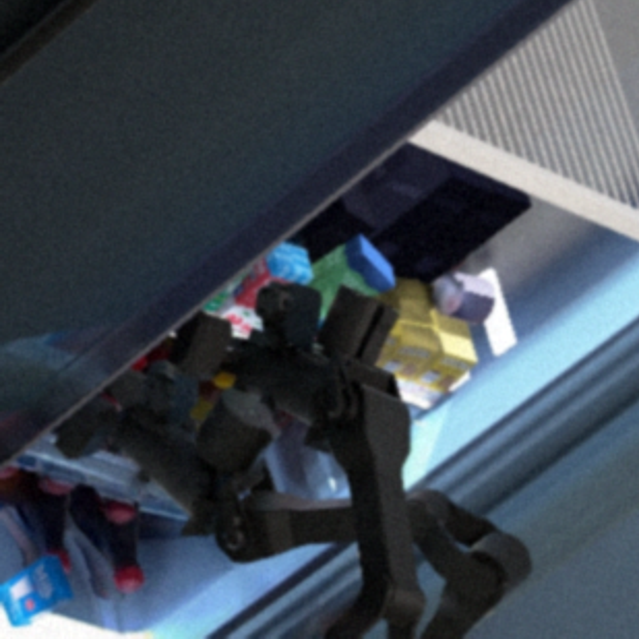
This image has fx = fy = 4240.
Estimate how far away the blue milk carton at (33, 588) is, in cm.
441.0
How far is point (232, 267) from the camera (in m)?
3.754
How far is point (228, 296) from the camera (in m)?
4.129
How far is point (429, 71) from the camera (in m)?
3.637
